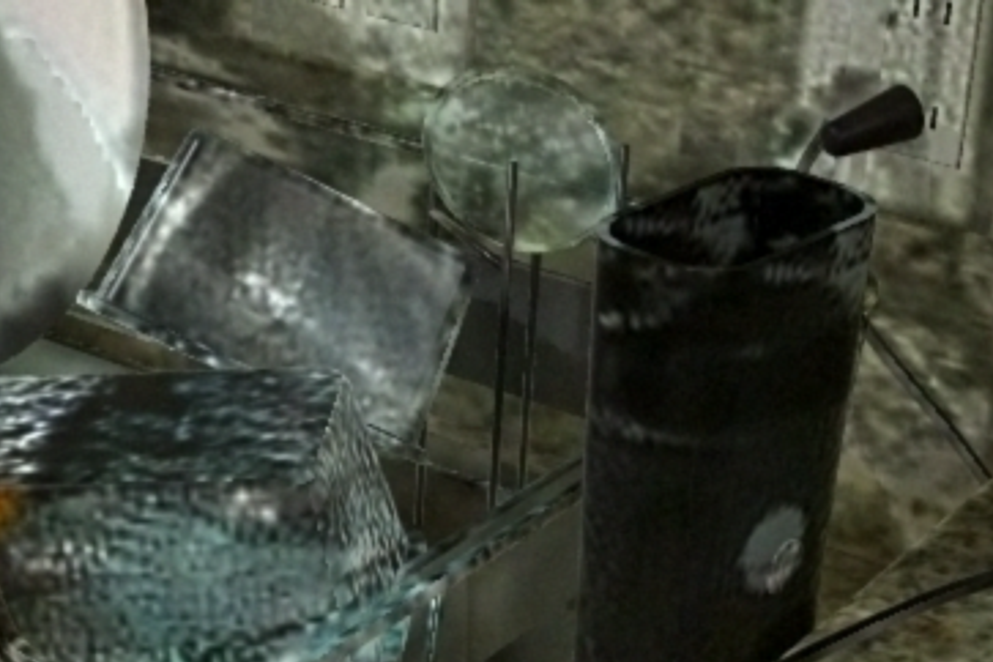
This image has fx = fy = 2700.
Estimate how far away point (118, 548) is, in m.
0.763
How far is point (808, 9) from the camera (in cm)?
97.3
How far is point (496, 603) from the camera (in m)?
0.879
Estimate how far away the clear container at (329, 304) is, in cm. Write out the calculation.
Real size ~ 11.6 cm
Edges: (141, 216), (448, 360)
Apparent size = sqrt((448 - 141)**2 + (360 - 216)**2) = 339 px
Depth = focal length * real size / apparent size = 2700 * 11.6 / 339 = 92.4 cm
